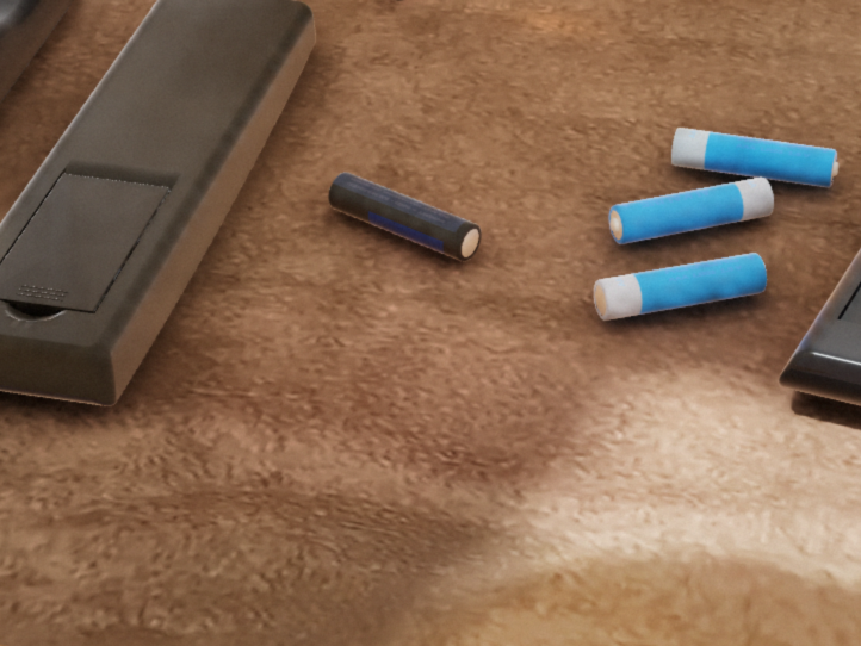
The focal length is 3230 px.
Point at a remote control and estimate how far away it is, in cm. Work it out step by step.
Position in the image: (150, 117)
Edges: (51, 150), (207, 247)
Size in the image = sqrt((207 - 51)^2 + (247 - 150)^2) = 184 px
Real size: about 5.0 cm
Distance from the camera = focal length * real size / size in the image = 3230 * 5.0 / 184 = 87.8 cm
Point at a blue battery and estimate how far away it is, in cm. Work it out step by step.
Position in the image: (747, 149)
Edges: (672, 145), (838, 169)
Size in the image = sqrt((838 - 672)^2 + (169 - 145)^2) = 168 px
Real size: about 4.4 cm
Distance from the camera = focal length * real size / size in the image = 3230 * 4.4 / 168 = 84.6 cm
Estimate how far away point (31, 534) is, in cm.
73.7
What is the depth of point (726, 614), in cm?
71.5
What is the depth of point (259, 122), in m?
0.875
